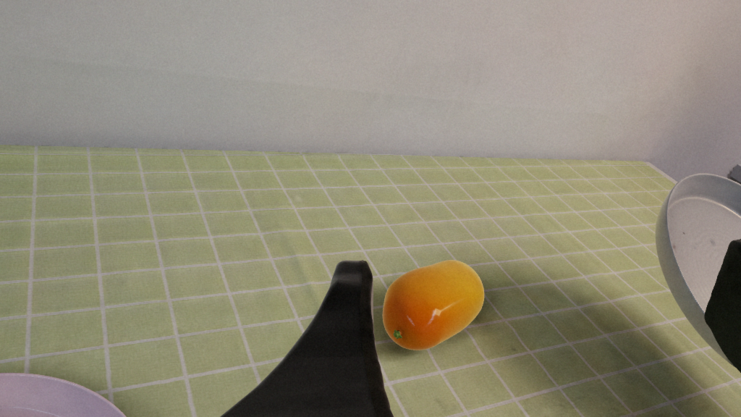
Query: which direction should the robot hand go, and how much, to face the point at (202, 386) straight on
Result: 5.3 inches to the left, 8.0 inches down
Query: Camera view: the point at (55, 269) left or right of the gripper?
Result: left
Query: distance from camera to the orange mango?
Result: about 17.0 inches
Query: Lateral shift needed to align the end effector with the point at (46, 285)?
Result: 10.3 inches to the left
Query: How much more must the gripper move forward for its fingers to be level with the point at (46, 285)?
Result: about 11.3 inches
